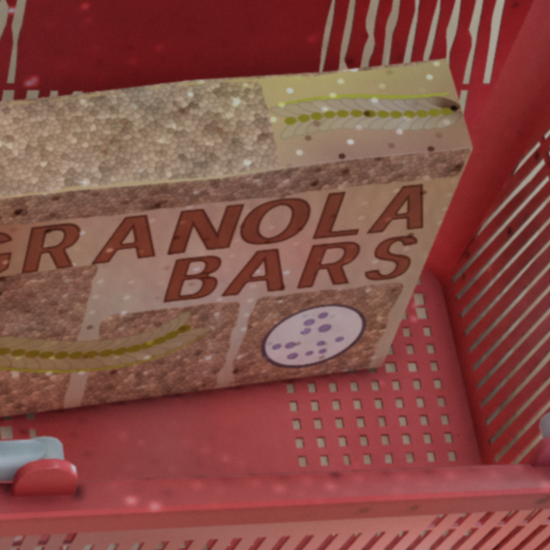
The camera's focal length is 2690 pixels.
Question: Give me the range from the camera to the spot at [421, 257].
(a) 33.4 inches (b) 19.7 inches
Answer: (a) 33.4 inches

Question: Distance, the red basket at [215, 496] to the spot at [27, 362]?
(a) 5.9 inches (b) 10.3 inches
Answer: (a) 5.9 inches

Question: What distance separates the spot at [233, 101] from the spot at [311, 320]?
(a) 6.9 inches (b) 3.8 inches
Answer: (b) 3.8 inches

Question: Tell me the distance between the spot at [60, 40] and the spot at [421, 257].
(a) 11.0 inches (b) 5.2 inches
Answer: (b) 5.2 inches

